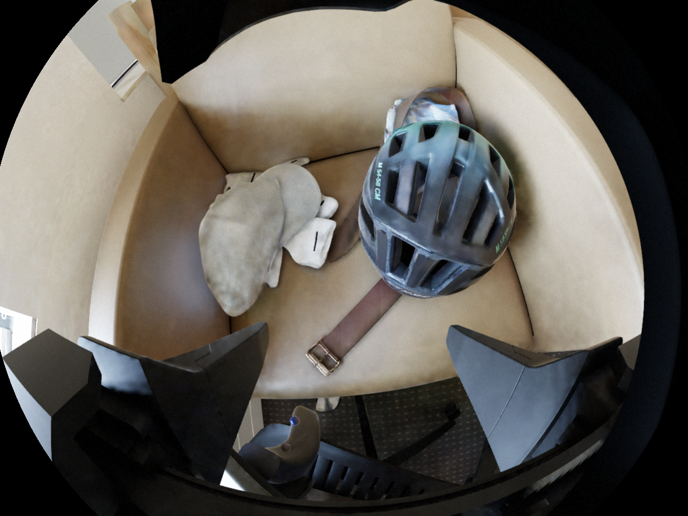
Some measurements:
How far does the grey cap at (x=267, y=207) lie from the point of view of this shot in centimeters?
38.1
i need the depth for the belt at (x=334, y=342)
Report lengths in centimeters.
35.6
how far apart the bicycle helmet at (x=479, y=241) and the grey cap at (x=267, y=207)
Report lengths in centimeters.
31.3
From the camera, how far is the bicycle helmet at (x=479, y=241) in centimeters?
23.2
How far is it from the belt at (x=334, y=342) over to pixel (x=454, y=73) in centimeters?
55.9
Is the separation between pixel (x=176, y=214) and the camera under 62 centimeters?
yep
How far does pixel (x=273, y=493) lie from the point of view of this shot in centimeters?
11.2
